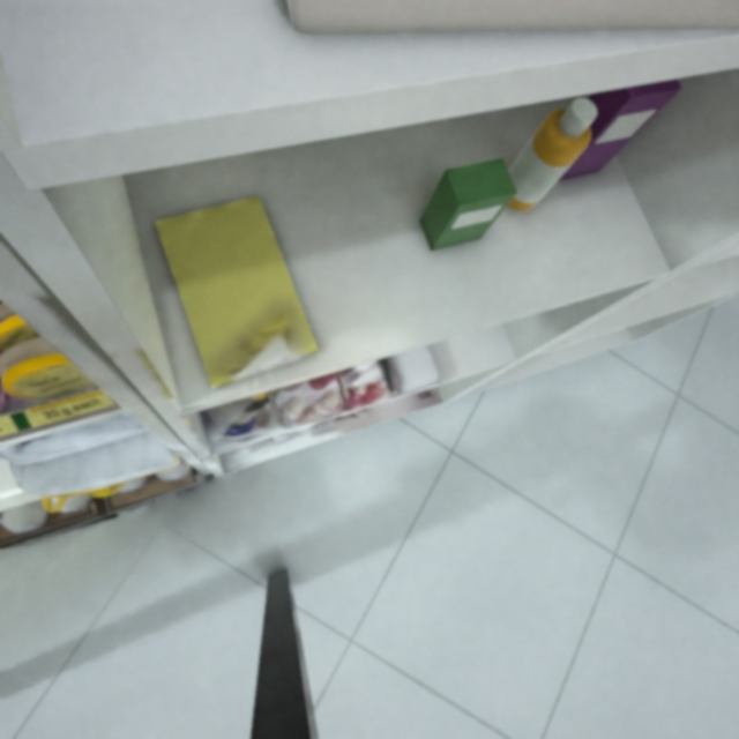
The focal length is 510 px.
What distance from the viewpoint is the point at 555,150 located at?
503 mm

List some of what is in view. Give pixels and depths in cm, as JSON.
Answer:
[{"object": "carton", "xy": [449, 219], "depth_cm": 50.9}, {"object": "yellow rectangular slab", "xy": [243, 255], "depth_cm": 52.0}, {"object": "bottle", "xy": [564, 125], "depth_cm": 49.1}]

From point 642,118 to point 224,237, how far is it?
0.46 m

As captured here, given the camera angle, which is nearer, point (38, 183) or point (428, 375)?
point (38, 183)

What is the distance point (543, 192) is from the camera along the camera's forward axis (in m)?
0.57

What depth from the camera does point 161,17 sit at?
161 mm

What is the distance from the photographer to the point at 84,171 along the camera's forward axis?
0.524 feet

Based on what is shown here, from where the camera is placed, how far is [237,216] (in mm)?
530

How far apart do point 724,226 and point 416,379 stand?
459 millimetres

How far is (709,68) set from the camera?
8.78 inches

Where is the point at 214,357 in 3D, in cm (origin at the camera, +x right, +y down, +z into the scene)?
(-14.9, -1.2, 49.0)

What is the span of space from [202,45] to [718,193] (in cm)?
59.0

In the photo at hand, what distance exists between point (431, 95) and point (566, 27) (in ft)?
0.19

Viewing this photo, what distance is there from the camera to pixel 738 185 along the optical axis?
0.53m

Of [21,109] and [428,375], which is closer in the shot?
[21,109]

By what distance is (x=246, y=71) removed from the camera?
0.16 meters

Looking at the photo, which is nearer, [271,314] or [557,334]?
[271,314]

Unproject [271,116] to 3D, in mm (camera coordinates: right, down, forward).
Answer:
(-31, -82, 164)
